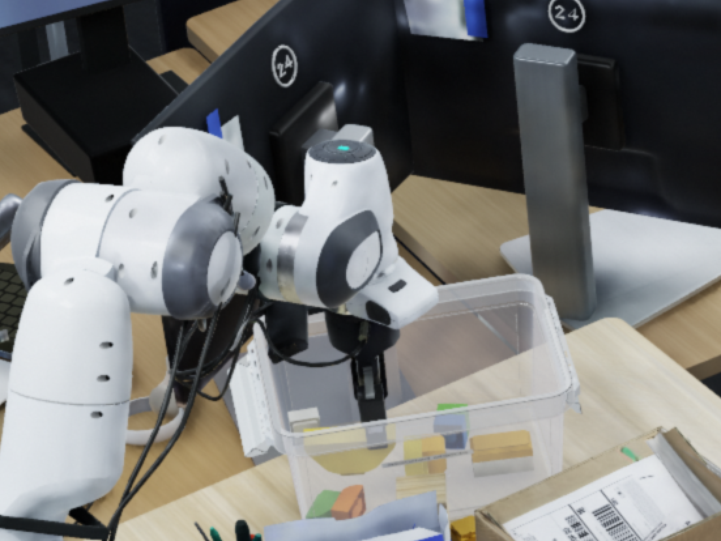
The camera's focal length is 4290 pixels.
Query: Please estimate how far pixel x=605, y=434 lies from the desk monitor at pixel x=538, y=62. (Unit: feet) Just the number.
Result: 1.5
Query: Please estimate how far pixel x=30, y=35 lies from pixel x=48, y=97. (Unit: feet) Just the number.
Result: 3.1
Query: Please estimate how far pixel x=702, y=89 lies from pixel x=18, y=511. (Unit: feet) Just the number.
Result: 4.1
